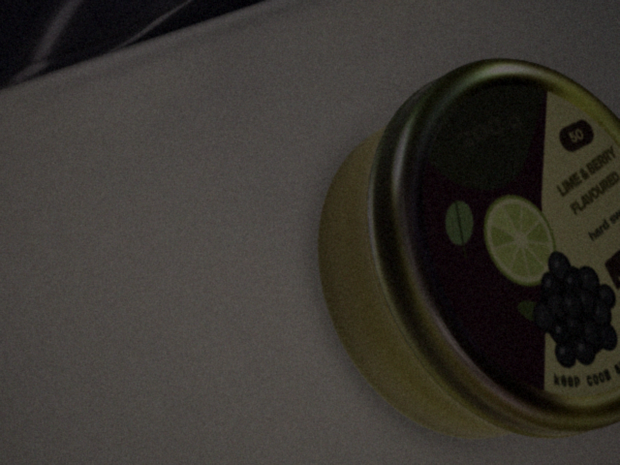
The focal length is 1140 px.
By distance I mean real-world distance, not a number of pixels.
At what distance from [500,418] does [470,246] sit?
0.04 metres

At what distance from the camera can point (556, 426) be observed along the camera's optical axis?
276 mm

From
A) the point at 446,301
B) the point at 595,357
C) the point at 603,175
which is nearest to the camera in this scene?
the point at 446,301

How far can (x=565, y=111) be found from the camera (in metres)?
0.31

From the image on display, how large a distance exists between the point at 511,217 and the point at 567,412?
0.164 ft

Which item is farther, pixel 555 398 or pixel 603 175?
pixel 603 175

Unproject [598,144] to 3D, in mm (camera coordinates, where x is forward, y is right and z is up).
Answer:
(314, 79, 24)

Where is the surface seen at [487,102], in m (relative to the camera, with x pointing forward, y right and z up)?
(0.295, 0.046, 0.034)

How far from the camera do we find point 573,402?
280 mm

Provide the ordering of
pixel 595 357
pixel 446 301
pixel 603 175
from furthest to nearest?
pixel 603 175 → pixel 595 357 → pixel 446 301

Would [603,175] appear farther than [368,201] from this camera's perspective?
Yes

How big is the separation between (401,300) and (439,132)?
0.04 meters

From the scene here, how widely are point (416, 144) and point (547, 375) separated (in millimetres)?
65

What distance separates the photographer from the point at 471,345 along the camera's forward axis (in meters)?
0.27

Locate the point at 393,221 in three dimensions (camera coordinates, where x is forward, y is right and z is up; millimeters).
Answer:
(269, 20, 3)

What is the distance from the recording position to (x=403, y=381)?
0.29 m

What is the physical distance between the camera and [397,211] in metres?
0.27

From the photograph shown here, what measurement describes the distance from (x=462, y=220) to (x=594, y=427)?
6.1 centimetres

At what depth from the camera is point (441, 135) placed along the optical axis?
0.929 feet

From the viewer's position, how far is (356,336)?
0.958 ft

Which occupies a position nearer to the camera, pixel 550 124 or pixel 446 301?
pixel 446 301

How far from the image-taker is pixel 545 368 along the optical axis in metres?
0.28
